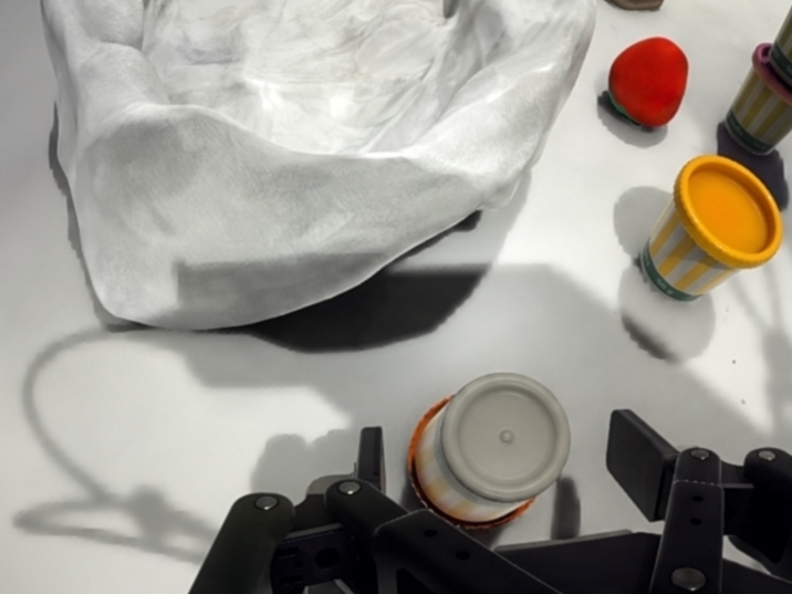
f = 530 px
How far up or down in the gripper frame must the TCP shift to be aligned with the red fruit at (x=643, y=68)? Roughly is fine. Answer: 0.15 metres up
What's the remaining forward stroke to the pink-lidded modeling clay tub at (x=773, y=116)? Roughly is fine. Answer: around 0.09 metres
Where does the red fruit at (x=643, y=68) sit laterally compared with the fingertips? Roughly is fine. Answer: 0.09 metres to the right
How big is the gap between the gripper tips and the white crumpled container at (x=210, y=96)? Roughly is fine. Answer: around 0.22 metres
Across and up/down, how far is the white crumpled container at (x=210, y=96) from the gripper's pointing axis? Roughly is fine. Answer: 0.13 metres to the left and 0.14 metres up
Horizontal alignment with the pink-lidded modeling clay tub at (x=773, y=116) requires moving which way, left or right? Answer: right
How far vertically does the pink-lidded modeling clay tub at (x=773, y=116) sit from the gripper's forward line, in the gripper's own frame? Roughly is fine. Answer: 0.13 metres up
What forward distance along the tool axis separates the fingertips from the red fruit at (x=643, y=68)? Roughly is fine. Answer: around 0.09 metres
